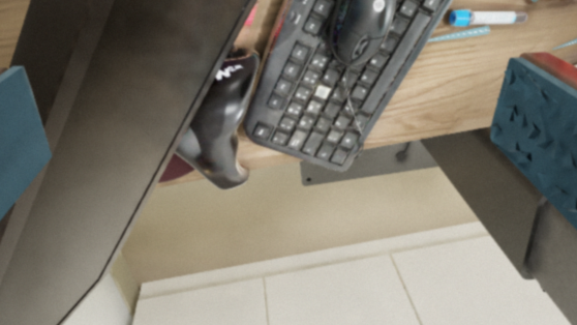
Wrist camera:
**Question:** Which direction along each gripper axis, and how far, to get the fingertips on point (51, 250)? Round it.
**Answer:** left by 13 cm; down by 14 cm; forward by 12 cm

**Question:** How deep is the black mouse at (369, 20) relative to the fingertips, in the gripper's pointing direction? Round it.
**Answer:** about 33 cm

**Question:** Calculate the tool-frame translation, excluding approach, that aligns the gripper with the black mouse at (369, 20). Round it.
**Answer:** right by 10 cm; down by 6 cm

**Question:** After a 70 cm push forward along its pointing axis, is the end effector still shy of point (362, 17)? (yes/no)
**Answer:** no

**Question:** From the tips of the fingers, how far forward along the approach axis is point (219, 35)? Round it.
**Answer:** about 26 cm

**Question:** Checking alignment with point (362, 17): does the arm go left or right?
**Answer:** right

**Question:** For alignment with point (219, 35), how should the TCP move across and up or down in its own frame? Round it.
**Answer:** left by 3 cm; down by 5 cm

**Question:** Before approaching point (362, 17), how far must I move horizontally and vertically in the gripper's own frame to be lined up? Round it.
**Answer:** right by 9 cm; down by 5 cm

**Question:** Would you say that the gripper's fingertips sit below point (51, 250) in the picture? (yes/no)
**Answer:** no

